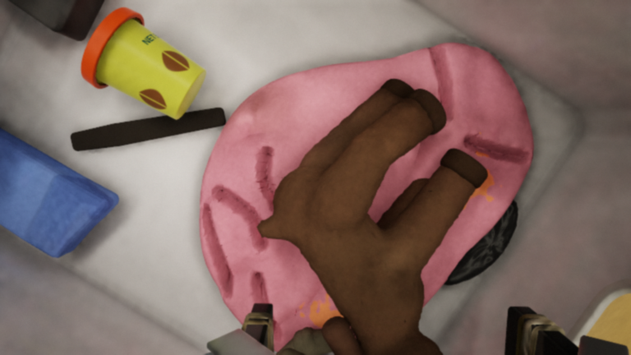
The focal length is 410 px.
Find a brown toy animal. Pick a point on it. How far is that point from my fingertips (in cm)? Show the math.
Where the fingertips would meet: at (384, 316), depth ≈ 16.2 cm
Brown toy animal: at (330, 218), depth ≈ 20.4 cm
Ahead = object depth - fingertip depth = 20.4 - 16.2 = 4.2 cm
Right of the fingertips ≈ -2.0 cm
Down from the fingertips ≈ -3.4 cm
Straight-line distance = √(ahead² + right² + down²) = √(4.2² + (-2.0)² + (-3.4)²) = 5.8 cm
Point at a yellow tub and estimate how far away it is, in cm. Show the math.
Pixel: (149, 70)
Edges: (136, 99), (165, 42)
Apparent size = √((165 - 136)² + (99 - 42)²) = 64 px
Real size ≈ 3.8 cm
Distance = focal length × real size / apparent size = 410 × 3.8 / 64 = 24.3 cm
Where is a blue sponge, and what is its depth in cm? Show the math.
Pixel: (38, 216)
Edges: (18, 236), (60, 162)
Apparent size = √((60 - 18)² + (236 - 162)²) = 85 px
Real size ≈ 5.3 cm
Distance = focal length × real size / apparent size = 410 × 5.3 / 85 = 25.6 cm
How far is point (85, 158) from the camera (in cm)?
27.7
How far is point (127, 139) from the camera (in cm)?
27.1
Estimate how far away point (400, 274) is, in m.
0.214
